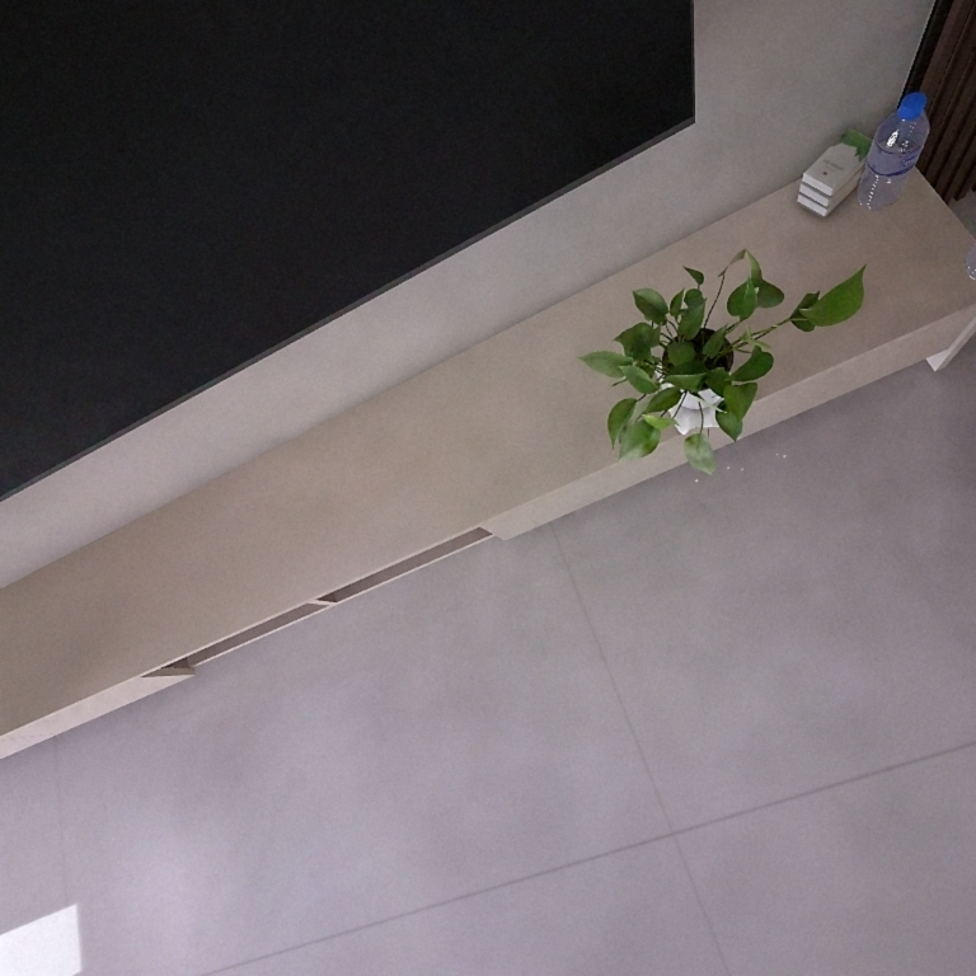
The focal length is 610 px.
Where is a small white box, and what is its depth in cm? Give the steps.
Location: (829, 177)
Endpoints: (826, 150), (852, 176)
Size in the image = √((852 - 826)² + (176 - 150)²) = 37 px
True size ≈ 6.1 cm
Distance from the camera = focal length × true size / size in the image = 610 × 6.1 / 37 = 100.6 cm
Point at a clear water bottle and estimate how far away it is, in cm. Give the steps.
Location: (888, 146)
Endpoints: (870, 148), (913, 166)
Size in the image = √((913 - 870)² + (166 - 148)²) = 47 px
True size ≈ 6.9 cm
Distance from the camera = focal length × true size / size in the image = 610 × 6.9 / 47 = 89.6 cm
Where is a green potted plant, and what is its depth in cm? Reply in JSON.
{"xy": [690, 360], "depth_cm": 88.1}
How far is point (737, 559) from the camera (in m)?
1.209
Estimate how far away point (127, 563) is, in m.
1.351
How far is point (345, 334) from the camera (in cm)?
104.0
